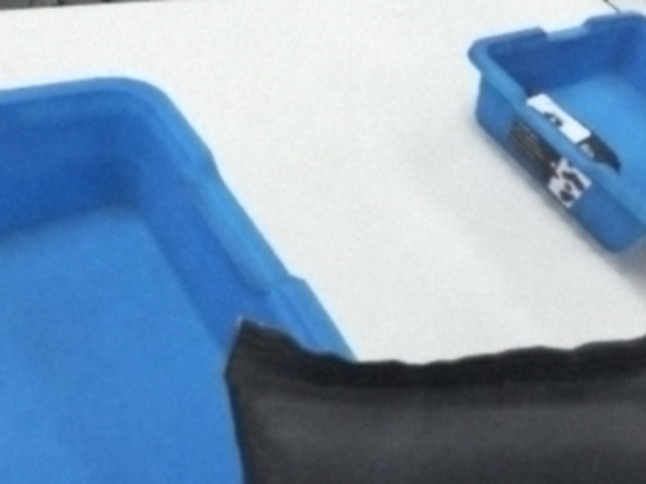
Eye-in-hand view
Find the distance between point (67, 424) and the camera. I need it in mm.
298
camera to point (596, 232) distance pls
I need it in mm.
380
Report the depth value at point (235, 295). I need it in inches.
11.4
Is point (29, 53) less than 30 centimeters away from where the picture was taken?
No.
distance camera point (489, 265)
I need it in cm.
37.0
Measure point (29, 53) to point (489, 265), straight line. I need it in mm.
363
